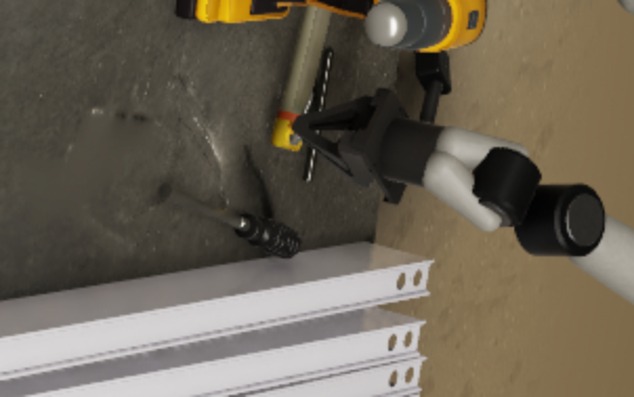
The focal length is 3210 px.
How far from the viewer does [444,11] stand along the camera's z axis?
268.4 cm

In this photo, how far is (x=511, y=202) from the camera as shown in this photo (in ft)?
9.138

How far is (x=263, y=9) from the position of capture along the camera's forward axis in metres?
2.801

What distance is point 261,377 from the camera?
9.495 feet

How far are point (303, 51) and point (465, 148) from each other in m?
0.228

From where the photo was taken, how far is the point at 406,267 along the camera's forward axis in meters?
3.091

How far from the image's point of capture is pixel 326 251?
121.67 inches

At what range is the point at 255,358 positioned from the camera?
2876 mm

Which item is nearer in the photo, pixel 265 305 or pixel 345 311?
pixel 265 305

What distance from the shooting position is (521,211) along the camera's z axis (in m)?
2.795

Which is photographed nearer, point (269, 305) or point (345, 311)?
point (269, 305)

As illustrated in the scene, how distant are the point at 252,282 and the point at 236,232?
7.5cm

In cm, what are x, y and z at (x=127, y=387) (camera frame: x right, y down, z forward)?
(-16.0, 15.9, 269.6)

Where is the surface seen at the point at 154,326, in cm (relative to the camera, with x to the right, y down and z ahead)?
(-13.8, 10.8, 271.3)

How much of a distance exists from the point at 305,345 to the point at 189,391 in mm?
187

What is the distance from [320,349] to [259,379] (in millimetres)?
107
